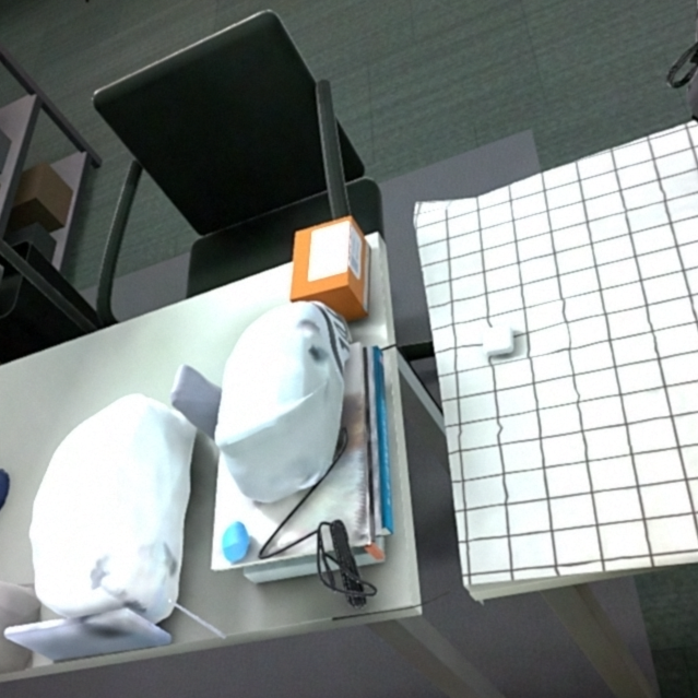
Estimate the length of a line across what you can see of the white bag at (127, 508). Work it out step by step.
Actual size: about 20.4 cm
Edges: (36, 498), (184, 515)
Apparent size = sqrt((184 - 36)^2 + (515 - 498)^2) = 149 px
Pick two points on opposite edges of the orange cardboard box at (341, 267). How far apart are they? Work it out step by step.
Actual size: about 11.8 cm
Edges: (292, 266), (370, 269)
Apparent size = sqrt((370 - 292)^2 + (269 - 266)^2) = 78 px
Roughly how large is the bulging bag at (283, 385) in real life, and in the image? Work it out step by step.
Actual size: about 26.6 cm
Edges: (266, 502), (296, 302)
Apparent size = sqrt((296 - 266)^2 + (502 - 302)^2) = 202 px
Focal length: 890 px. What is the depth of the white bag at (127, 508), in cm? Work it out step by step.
Depth = focal length * actual size / apparent size = 890 * 20.4 / 149 = 121.9 cm
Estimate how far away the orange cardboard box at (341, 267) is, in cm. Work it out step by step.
Depth = focal length * actual size / apparent size = 890 * 11.8 / 78 = 134.6 cm
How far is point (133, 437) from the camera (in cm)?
116.4
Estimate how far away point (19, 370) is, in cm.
167.2
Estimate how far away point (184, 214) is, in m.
2.088
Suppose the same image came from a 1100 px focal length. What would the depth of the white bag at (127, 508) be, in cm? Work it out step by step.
Depth = focal length * actual size / apparent size = 1100 * 20.4 / 149 = 150.6 cm
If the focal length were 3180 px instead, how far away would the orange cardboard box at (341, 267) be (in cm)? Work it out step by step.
Depth = focal length * actual size / apparent size = 3180 * 11.8 / 78 = 481.1 cm
